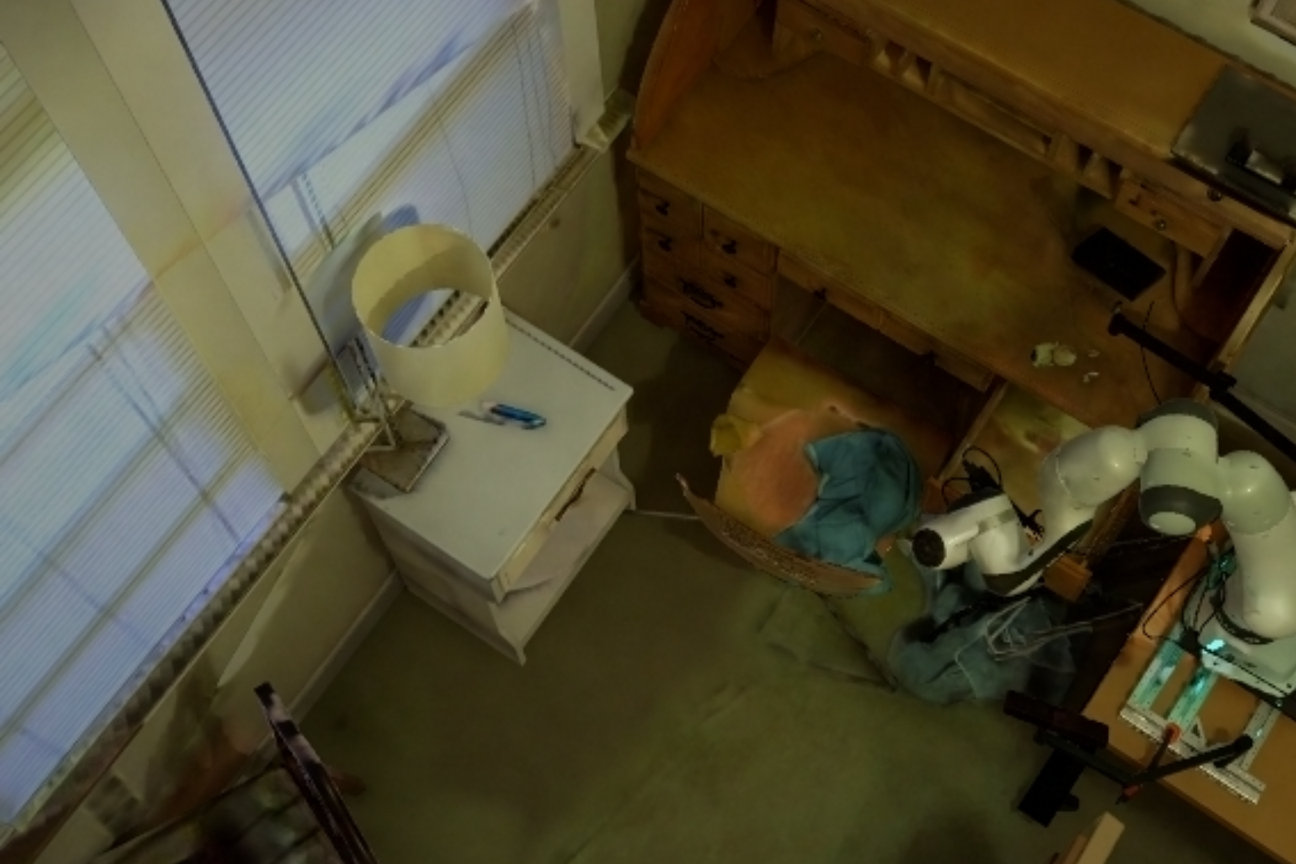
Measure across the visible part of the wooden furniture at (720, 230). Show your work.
True size: about 34.0 cm
Edges: (635, 181), (772, 261)
Size in pixels = sqrt((772 - 635)^2 + (261 - 181)^2) = 159 px
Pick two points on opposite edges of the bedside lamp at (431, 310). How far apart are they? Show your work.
True size: about 31.0 cm
Edges: (399, 229), (468, 399)
Size in pixels = sqrt((468 - 399)^2 + (399 - 229)^2) = 183 px
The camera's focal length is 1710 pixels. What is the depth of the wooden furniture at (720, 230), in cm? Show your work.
Distance from the camera = focal length * true size / size in pixels = 1710 * 34.0 / 159 = 365.7 cm
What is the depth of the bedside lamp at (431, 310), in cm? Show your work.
Distance from the camera = focal length * true size / size in pixels = 1710 * 31.0 / 183 = 289.7 cm
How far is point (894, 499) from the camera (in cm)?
355.2
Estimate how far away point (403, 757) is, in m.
3.77
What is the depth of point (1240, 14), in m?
3.07
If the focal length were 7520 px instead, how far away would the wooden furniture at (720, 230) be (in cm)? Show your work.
Distance from the camera = focal length * true size / size in pixels = 7520 * 34.0 / 159 = 1608.1 cm
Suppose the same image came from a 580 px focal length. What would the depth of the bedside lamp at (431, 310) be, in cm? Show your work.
Distance from the camera = focal length * true size / size in pixels = 580 * 31.0 / 183 = 98.3 cm
